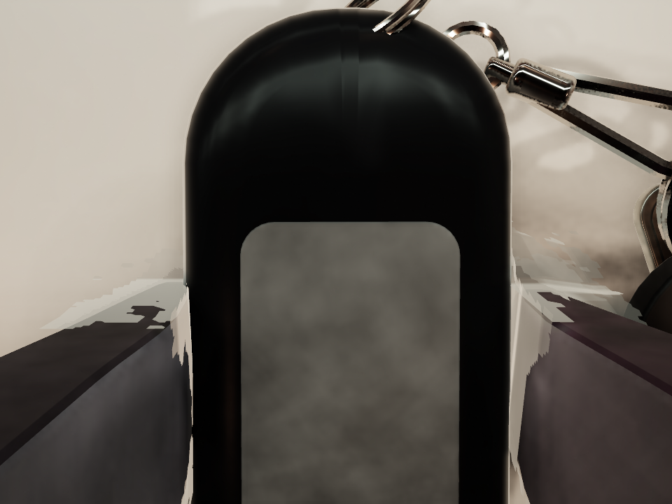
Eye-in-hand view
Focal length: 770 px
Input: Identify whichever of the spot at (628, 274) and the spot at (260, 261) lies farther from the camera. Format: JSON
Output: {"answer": "spot at (628, 274)"}
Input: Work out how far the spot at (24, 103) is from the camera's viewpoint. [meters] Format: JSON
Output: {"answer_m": 0.117}
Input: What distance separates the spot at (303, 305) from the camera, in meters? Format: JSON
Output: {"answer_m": 0.080}
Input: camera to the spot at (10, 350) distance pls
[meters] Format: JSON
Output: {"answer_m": 0.120}
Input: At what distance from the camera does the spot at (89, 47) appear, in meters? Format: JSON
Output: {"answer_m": 0.116}
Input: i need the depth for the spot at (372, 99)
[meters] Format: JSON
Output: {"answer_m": 0.080}
